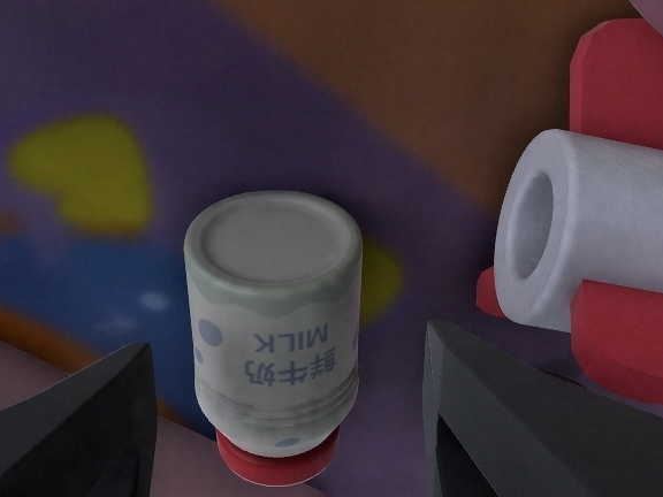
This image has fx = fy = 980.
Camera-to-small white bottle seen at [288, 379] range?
Roughly 14.3 cm
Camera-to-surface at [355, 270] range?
Roughly 14.0 cm
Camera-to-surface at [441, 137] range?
Roughly 14.9 cm
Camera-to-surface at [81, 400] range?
Roughly 10.0 cm
